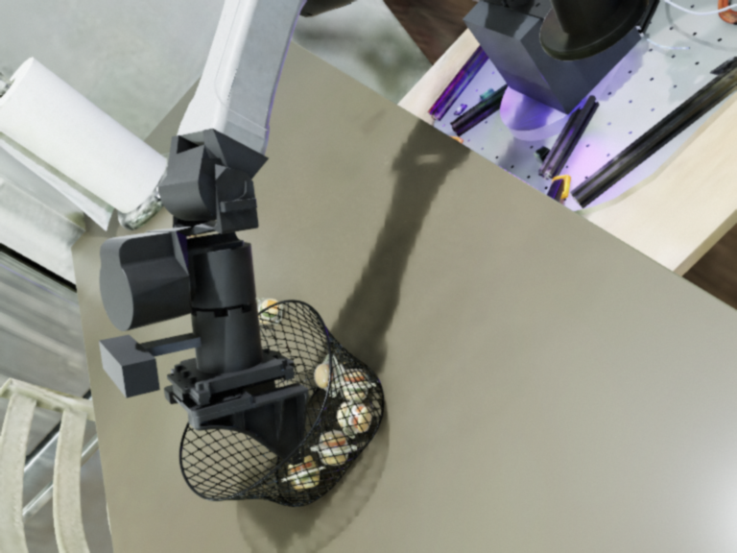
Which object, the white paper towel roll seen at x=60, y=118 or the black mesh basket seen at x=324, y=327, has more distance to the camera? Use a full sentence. In this photo, of the white paper towel roll seen at x=60, y=118 and the black mesh basket seen at x=324, y=327, the more distant one is the white paper towel roll.
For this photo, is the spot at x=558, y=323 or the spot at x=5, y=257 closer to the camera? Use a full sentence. Looking at the spot at x=558, y=323 and the spot at x=5, y=257, what sits nearer the lens is the spot at x=558, y=323.
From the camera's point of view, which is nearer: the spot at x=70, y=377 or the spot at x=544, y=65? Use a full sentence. Between the spot at x=70, y=377 and the spot at x=544, y=65, the one that comes first in depth is the spot at x=544, y=65.
